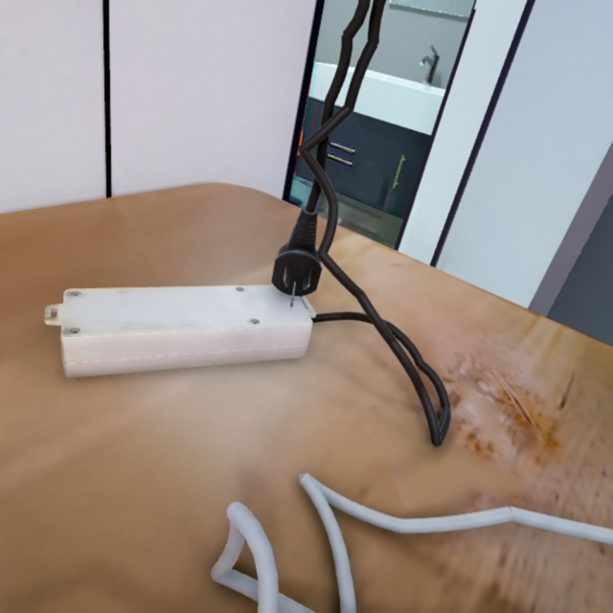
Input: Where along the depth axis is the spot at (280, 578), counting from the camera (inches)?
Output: 7.9 inches
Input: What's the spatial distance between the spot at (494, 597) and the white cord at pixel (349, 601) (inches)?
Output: 2.9 inches
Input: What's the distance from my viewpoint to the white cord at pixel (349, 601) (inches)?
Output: 7.5 inches
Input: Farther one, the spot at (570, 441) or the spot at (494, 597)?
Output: the spot at (570, 441)
